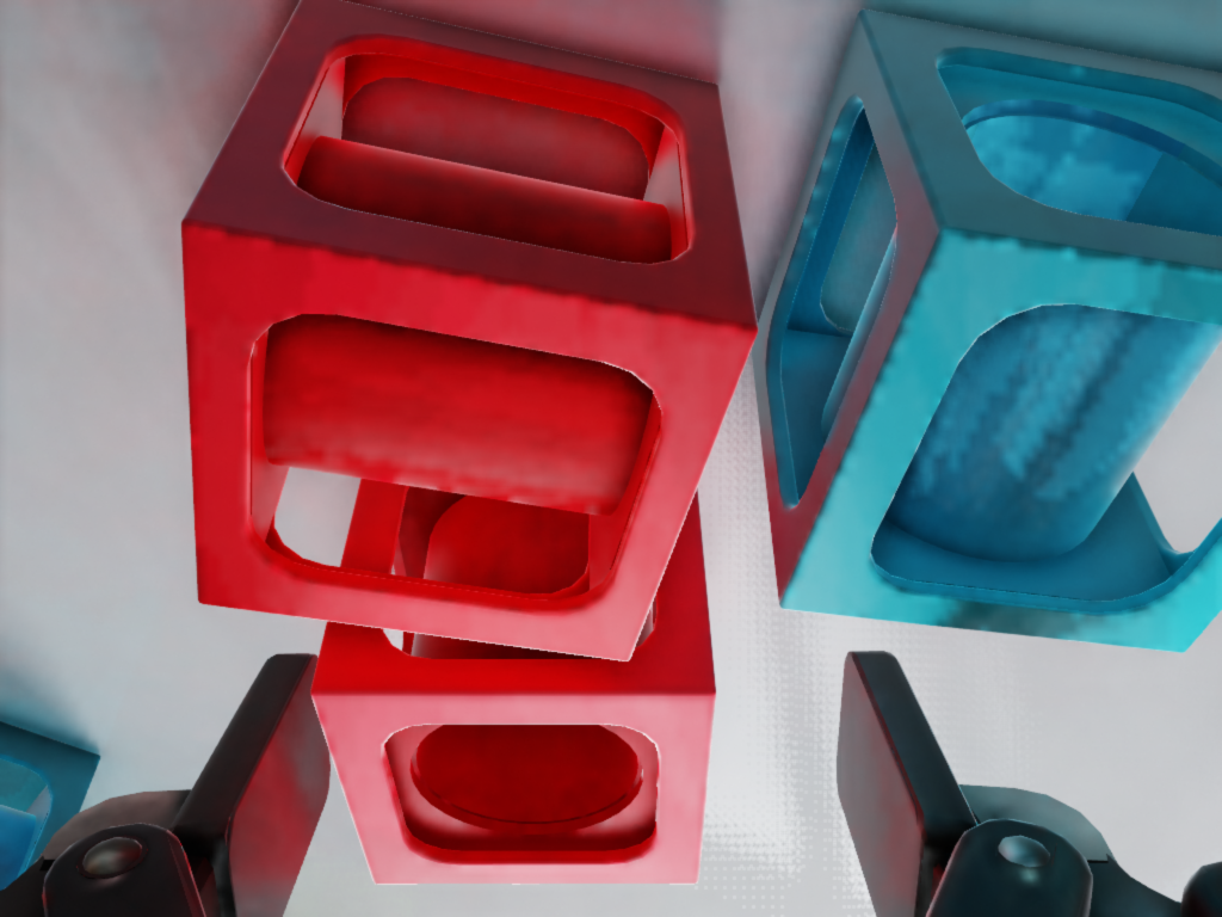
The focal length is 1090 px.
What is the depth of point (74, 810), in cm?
19.9
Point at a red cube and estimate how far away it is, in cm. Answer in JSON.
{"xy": [525, 324], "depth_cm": 8.6}
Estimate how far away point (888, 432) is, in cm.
9.4
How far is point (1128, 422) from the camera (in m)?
0.10
